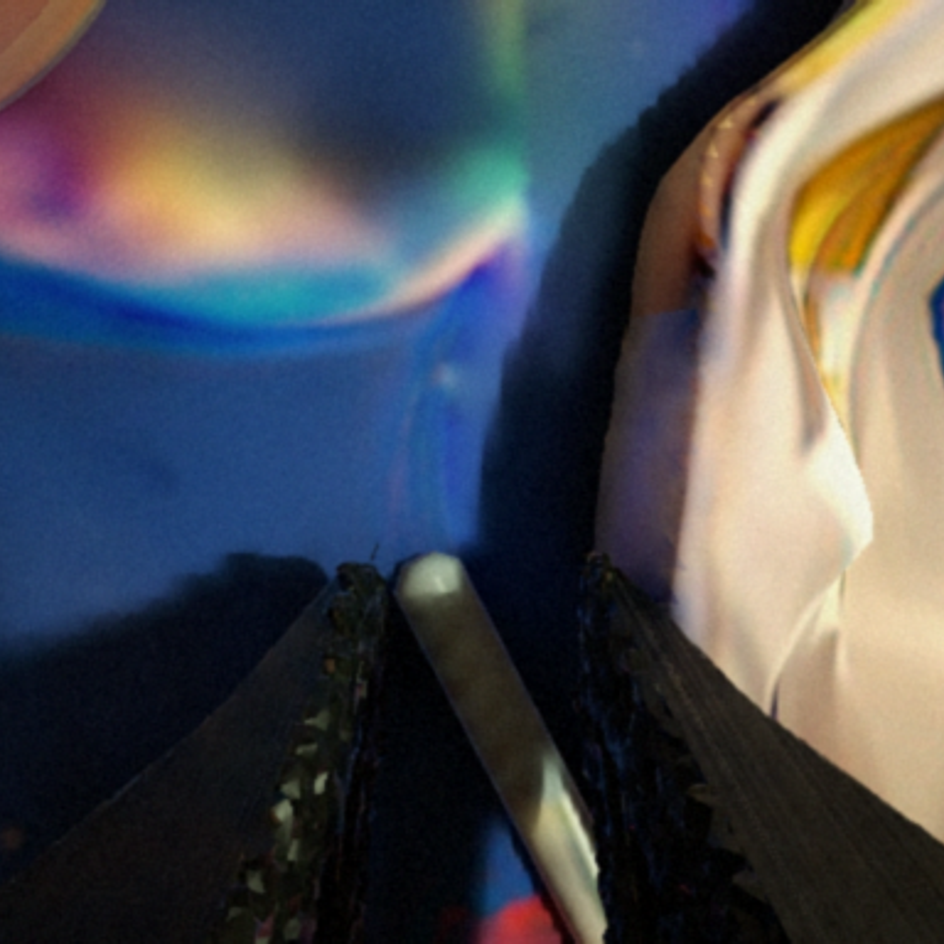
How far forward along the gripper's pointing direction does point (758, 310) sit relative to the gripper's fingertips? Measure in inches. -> 0.3in
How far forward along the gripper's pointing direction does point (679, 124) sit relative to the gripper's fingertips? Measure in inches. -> 1.9in
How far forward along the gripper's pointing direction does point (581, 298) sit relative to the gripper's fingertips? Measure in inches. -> 1.3in
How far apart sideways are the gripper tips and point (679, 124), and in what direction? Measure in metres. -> 0.028m to the right
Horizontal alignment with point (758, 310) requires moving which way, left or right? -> right
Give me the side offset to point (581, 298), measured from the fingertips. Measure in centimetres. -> 1.4cm to the right
